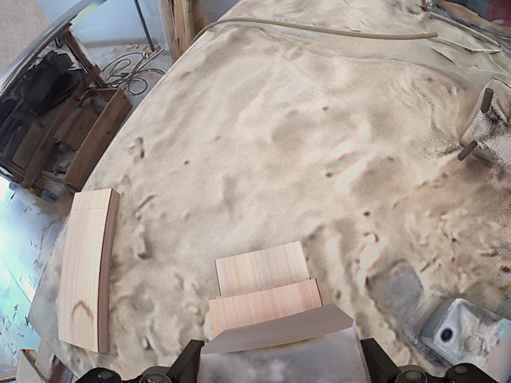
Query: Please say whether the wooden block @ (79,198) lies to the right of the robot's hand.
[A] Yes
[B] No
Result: [B]
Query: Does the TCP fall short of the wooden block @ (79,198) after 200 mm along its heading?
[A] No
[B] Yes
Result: [A]
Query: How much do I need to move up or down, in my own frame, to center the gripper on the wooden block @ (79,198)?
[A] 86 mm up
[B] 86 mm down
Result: [A]
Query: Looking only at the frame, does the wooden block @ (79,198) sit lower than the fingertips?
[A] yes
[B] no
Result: [B]
